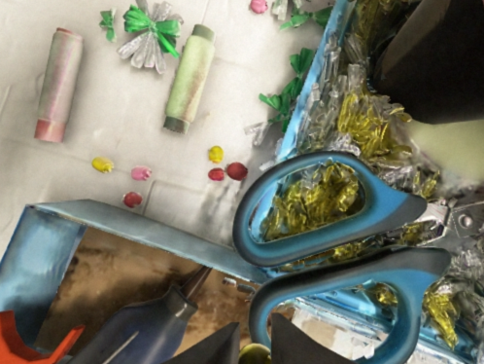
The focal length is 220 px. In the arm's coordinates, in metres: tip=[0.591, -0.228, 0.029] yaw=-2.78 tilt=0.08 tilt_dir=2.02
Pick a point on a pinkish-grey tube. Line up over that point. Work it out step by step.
Pinkish-grey tube: at (57, 116)
Spot straight below the gripper: (258, 302)
Gap right in the picture ≈ -0.112 m
Gap up in the picture ≈ 0.081 m
Picture right, in the arm's axes = (cos(yaw), sin(yaw)) = (cos(-2.78), sin(-2.78)) = (-0.935, -0.354)
Picture up, in the arm's axes = (-sin(yaw), cos(yaw)) = (0.354, -0.935)
Move = gap right × picture right + gap up × picture up = -0.112 × (-0.935, -0.354) + 0.081 × (0.354, -0.935) = (0.133, -0.036) m
New position = tip + move = (0.591, -0.228) + (0.133, -0.036) = (0.724, -0.264) m
Length of the move = √(0.133² + (-0.036)²) = 0.138 m
Lined up to begin with (within 0.02 m)? 0.138 ≥ 0.02, so no
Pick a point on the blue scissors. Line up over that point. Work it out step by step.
Blue scissors: at (395, 272)
Spot straight below the gripper: (258, 302)
Gap right in the picture ≈ 0.059 m
Gap up in the picture ≈ 0.007 m
Picture right, in the arm's axes = (cos(yaw), sin(yaw)) = (cos(-2.78), sin(-2.78)) = (-0.935, -0.354)
Picture up, in the arm's axes = (-sin(yaw), cos(yaw)) = (0.354, -0.935)
Move = gap right × picture right + gap up × picture up = 0.059 × (-0.935, -0.354) + 0.007 × (0.354, -0.935) = (-0.053, -0.027) m
New position = tip + move = (0.591, -0.228) + (-0.053, -0.027) = (0.538, -0.255) m
Length of the move = √((-0.053)² + (-0.027)²) = 0.059 m
Lined up to begin with (within 0.02 m)? 0.059 ≥ 0.02, so no
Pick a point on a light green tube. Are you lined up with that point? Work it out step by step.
Light green tube: at (187, 83)
Spot straight below the gripper: (258, 302)
Gap right in the picture ≈ -0.040 m
Gap up in the picture ≈ 0.097 m
Picture right, in the arm's axes = (cos(yaw), sin(yaw)) = (cos(-2.78), sin(-2.78)) = (-0.935, -0.354)
Picture up, in the arm's axes = (-sin(yaw), cos(yaw)) = (0.354, -0.935)
Move = gap right × picture right + gap up × picture up = -0.040 × (-0.935, -0.354) + 0.097 × (0.354, -0.935) = (0.072, -0.077) m
New position = tip + move = (0.591, -0.228) + (0.072, -0.077) = (0.663, -0.305) m
Length of the move = √(0.072² + (-0.077)²) = 0.105 m
Lined up (within 0.02 m)? 0.105 ≥ 0.02, so no
